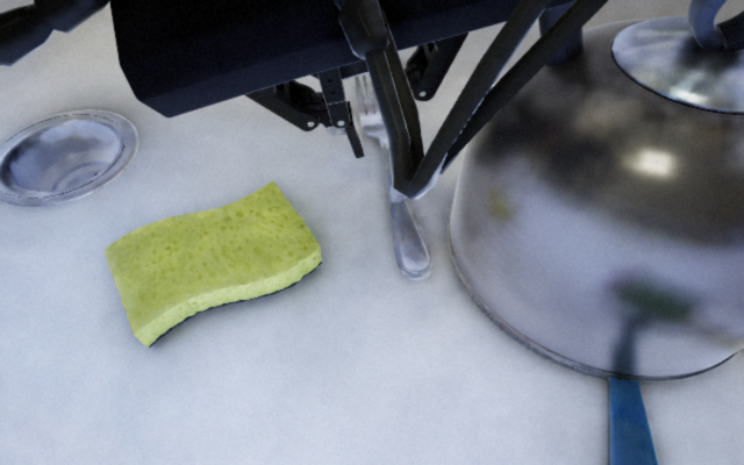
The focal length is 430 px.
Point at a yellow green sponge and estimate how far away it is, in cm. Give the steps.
Location: (185, 271)
Opposite edges: (121, 297), (303, 219)
Apparent size = sqrt((303 - 121)^2 + (297 - 219)^2) = 198 px
Actual size: about 11.5 cm
Depth = focal length * actual size / apparent size = 430 * 11.5 / 198 = 25.0 cm
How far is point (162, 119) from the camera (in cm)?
37.5
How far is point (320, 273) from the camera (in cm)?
27.9
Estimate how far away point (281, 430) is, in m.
0.222
